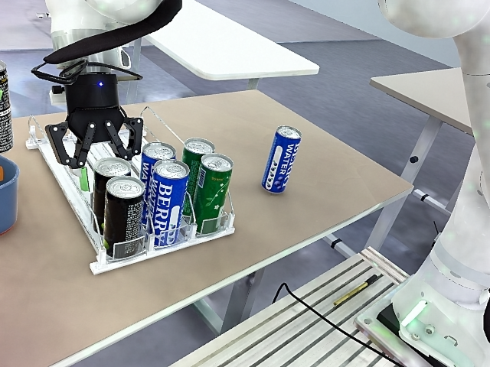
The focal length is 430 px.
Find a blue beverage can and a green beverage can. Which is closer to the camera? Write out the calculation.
Blue beverage can: pixel (166, 181), depth ≈ 60.1 cm
Green beverage can: pixel (210, 193), depth ≈ 66.7 cm
Comparison: 60.1 < 66.7
Closer to the camera: blue beverage can
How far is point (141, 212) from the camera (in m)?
0.604
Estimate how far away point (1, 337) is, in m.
0.503
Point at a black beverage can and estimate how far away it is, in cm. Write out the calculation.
Position in the image: (120, 212)
Edges: (122, 242), (125, 175)
Apparent size = √((125 − 122)² + (242 − 175)²) = 67 px
Actual size ≈ 9.5 cm
Distance = focal length × actual size ÷ apparent size = 430 × 9.5 ÷ 67 = 61.0 cm
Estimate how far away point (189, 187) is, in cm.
71.0
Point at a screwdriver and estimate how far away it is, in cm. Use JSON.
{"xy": [334, 303], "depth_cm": 84.6}
